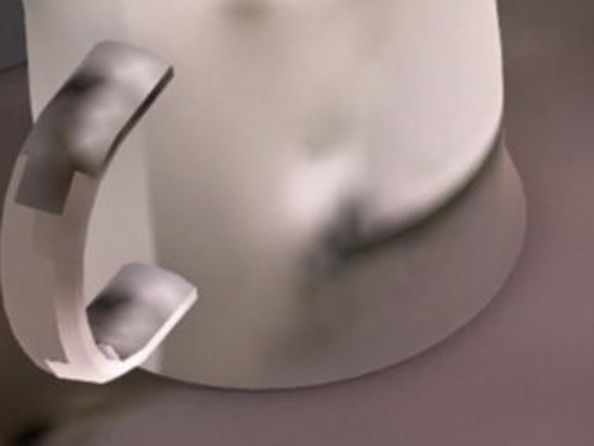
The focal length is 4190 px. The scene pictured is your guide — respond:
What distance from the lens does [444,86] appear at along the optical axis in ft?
1.997

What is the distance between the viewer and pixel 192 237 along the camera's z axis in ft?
2.007

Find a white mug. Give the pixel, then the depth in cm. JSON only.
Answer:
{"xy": [287, 17], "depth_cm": 58.3}

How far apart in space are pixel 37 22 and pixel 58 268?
46mm

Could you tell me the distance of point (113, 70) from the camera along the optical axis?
58.8 centimetres

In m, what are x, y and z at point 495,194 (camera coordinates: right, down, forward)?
(0.030, -0.004, 0.637)

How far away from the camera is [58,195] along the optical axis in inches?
22.76

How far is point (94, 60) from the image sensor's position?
23.24 inches

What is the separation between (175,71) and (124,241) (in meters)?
0.038

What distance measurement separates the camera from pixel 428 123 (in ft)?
1.998

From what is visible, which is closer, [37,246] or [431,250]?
[37,246]

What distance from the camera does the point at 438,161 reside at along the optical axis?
0.614m

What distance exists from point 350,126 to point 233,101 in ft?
0.060

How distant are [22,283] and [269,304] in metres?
0.049

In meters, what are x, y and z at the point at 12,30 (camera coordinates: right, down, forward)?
(-0.046, -0.031, 0.683)

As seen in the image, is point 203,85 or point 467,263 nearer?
point 203,85

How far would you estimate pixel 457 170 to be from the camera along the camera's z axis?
24.39 inches
